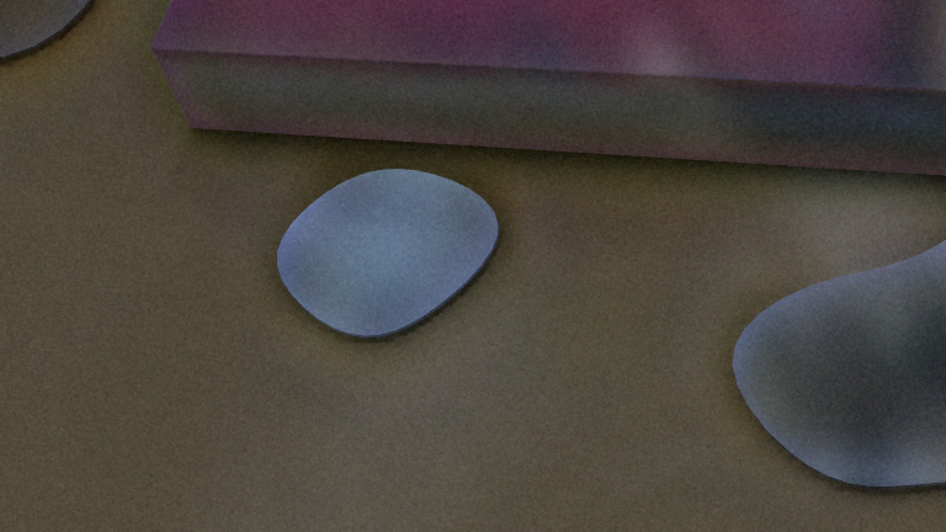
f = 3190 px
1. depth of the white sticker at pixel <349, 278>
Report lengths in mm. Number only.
527
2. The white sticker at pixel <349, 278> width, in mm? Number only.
34
